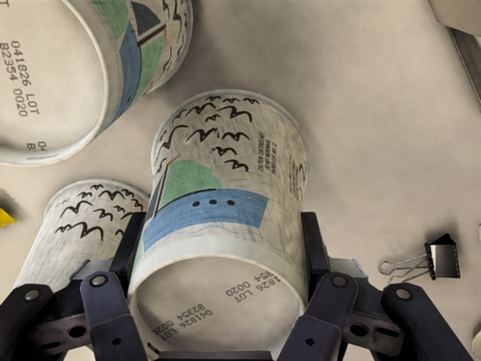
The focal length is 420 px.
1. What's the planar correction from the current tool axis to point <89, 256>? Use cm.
Move the gripper 7.5 centimeters left and 4.1 centimeters down.
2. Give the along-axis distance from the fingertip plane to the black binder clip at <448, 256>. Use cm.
8.5 centimeters forward.
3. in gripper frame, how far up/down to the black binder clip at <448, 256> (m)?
You'd move 0.088 meters down.
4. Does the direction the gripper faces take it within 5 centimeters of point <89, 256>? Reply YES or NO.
NO
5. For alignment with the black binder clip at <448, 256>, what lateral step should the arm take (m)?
It comes to 0.156 meters right.
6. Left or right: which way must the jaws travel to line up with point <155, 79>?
Confirmed: left.
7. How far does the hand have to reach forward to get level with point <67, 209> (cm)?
Still 6.7 centimeters.
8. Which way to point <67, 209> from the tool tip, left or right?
Left for point <67, 209>.
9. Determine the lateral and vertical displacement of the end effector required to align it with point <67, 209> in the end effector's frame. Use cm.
The sideways and vertical offset from the gripper's axis to point <67, 209> is 10.0 centimeters left and 3.6 centimeters down.
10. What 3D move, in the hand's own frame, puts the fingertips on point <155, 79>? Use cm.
In the end effector's own frame, reaching point <155, 79> takes a move of 3.1 centimeters left, 5.4 centimeters up and 3.4 centimeters forward.
